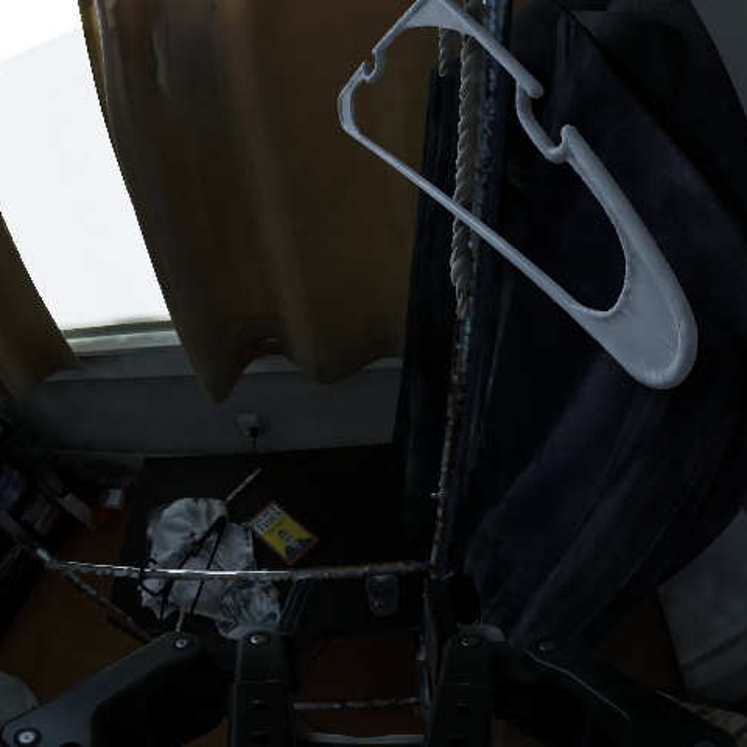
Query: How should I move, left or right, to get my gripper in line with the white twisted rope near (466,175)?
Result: right
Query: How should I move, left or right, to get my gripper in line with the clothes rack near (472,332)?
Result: right
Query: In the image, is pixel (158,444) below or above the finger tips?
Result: above
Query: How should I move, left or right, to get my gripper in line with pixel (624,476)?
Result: right
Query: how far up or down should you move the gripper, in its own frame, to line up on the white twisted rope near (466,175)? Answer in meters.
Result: up 0.194
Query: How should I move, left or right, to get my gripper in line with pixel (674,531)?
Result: right
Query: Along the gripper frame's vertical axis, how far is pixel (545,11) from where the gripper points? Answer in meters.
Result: up 0.305
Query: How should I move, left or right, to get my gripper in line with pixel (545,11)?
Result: right
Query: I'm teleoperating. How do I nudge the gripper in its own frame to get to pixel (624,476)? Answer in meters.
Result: right 0.121 / up 0.027 / forward 0.055
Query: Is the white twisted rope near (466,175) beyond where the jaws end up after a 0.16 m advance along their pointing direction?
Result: no
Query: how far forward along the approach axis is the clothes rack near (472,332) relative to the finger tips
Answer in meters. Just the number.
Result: 0.210
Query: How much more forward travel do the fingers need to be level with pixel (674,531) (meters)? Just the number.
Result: 0.049
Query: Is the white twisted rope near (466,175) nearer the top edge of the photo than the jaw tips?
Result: yes
